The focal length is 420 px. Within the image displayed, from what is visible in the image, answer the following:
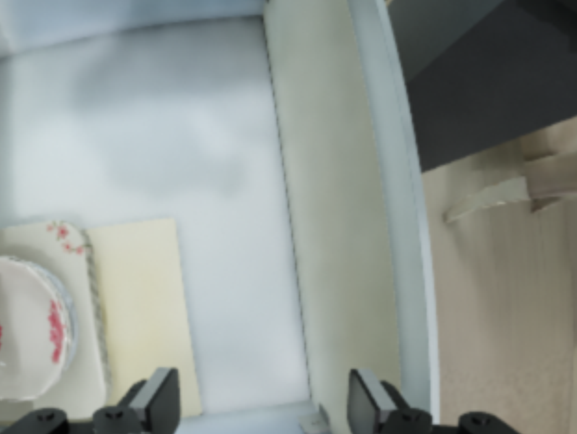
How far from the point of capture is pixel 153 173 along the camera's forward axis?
0.517 m

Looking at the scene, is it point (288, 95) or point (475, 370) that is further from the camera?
point (475, 370)

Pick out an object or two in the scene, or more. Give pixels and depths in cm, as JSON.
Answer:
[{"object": "white bowl", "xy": [0, 347], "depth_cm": 39.8}]

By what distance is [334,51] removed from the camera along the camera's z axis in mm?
282

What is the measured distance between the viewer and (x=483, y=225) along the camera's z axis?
1.119 metres

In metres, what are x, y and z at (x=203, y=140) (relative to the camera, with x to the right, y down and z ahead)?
(-0.109, -0.100, 0.531)

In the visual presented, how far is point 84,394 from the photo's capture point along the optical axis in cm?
42.4

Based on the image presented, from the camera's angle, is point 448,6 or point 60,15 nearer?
point 448,6

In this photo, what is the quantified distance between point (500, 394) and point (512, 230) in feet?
1.621

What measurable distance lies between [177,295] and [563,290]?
123.0 centimetres

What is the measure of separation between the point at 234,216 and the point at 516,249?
0.968 metres

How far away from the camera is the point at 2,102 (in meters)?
0.490

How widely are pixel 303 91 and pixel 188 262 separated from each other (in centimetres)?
25.7

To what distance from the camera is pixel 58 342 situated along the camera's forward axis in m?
0.401

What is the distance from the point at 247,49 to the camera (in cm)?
55.1

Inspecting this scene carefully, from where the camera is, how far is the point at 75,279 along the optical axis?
0.435 meters

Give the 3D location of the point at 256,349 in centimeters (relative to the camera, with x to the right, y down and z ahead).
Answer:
(-4.0, 17.0, 52.0)

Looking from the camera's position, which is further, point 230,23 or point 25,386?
point 230,23
